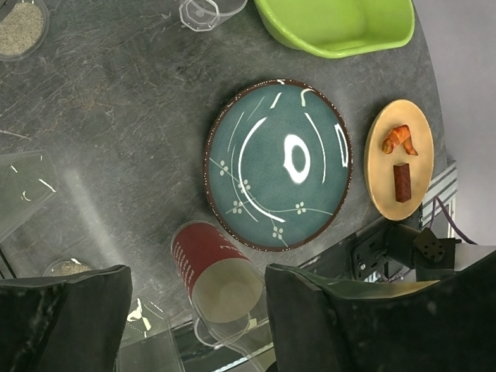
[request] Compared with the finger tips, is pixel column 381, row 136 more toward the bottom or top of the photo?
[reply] top
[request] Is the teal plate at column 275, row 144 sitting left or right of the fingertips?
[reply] right
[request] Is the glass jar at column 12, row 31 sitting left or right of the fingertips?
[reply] left
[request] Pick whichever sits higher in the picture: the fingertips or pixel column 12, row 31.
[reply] pixel column 12, row 31
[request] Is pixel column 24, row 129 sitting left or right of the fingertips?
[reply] left
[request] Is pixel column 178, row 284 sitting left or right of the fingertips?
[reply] left
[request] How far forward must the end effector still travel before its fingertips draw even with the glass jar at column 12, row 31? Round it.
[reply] 16 cm
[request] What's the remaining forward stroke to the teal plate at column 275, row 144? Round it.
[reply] 24 cm
